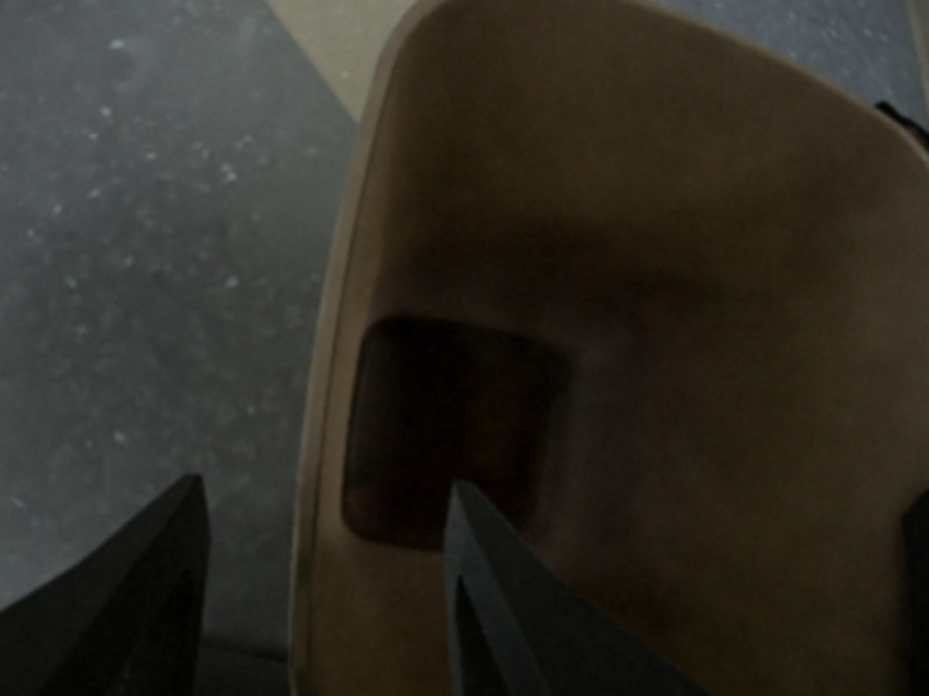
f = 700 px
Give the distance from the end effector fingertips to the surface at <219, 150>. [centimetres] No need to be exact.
Approx. 34 centimeters.
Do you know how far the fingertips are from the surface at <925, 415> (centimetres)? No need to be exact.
Approx. 20 centimeters.
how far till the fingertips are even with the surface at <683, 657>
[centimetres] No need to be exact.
Approx. 5 centimeters.
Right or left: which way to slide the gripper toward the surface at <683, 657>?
Right.
